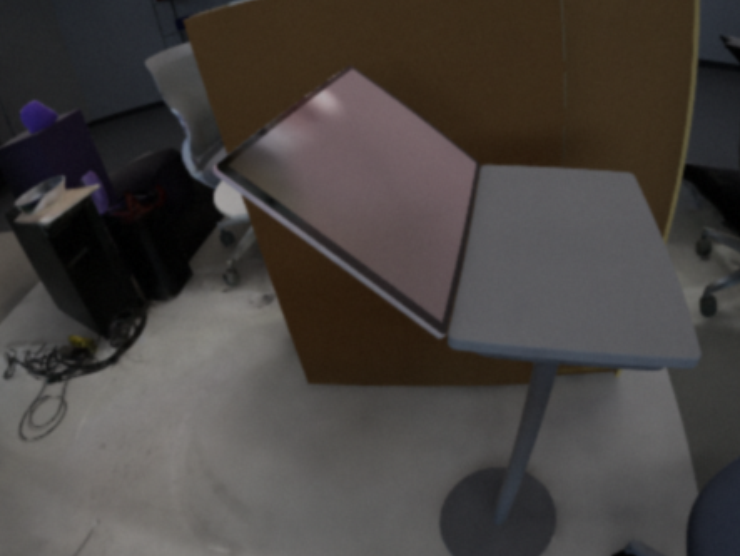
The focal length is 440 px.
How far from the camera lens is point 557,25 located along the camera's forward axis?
58.1 centimetres

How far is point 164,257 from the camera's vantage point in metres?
1.559

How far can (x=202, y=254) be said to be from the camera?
187.6 cm

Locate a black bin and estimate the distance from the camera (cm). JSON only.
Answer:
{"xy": [159, 261], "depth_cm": 153.2}

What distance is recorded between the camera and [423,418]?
3.565ft

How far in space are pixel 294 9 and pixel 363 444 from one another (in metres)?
0.964

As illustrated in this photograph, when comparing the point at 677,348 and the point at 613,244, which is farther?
the point at 613,244

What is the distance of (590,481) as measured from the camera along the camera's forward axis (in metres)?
0.862

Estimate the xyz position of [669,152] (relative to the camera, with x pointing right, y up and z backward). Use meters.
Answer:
(0.579, 0.230, -0.686)

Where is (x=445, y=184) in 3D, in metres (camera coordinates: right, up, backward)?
(0.079, 0.096, -0.443)

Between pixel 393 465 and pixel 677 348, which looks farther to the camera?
pixel 393 465

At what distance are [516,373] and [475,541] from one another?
0.451 metres

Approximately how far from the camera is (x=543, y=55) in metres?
0.617

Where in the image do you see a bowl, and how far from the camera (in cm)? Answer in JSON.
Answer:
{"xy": [45, 201], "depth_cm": 119.3}

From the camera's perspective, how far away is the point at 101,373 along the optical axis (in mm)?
1340

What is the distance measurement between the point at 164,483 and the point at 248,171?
3.405 ft

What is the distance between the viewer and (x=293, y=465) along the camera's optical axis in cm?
101.8

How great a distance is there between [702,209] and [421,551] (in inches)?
72.55
